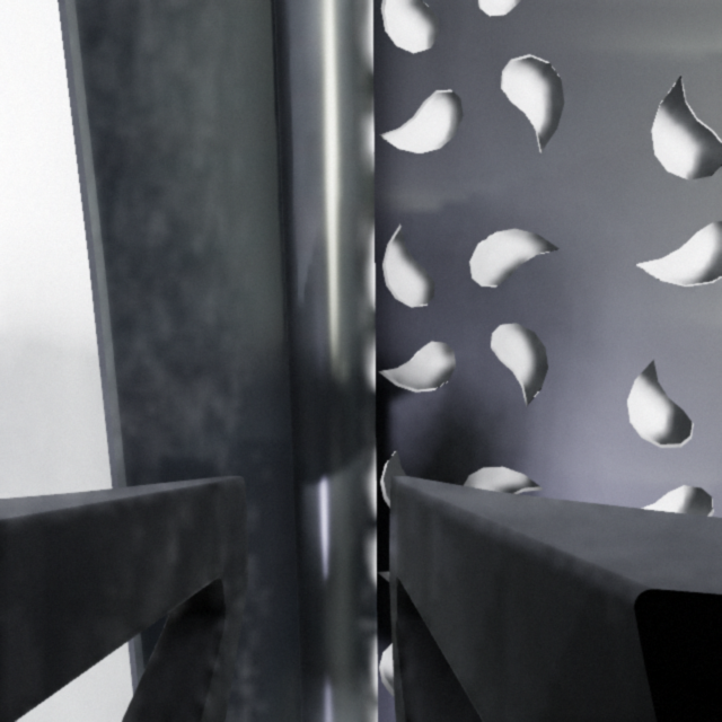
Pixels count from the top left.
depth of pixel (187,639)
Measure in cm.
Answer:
About 6.8 centimeters
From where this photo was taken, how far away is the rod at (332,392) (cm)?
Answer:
About 9.0 centimeters
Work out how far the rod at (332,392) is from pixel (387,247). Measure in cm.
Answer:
About 2.3 centimeters
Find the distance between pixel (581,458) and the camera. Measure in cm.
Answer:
About 9.1 centimeters
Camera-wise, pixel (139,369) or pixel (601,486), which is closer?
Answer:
Pixel (139,369)
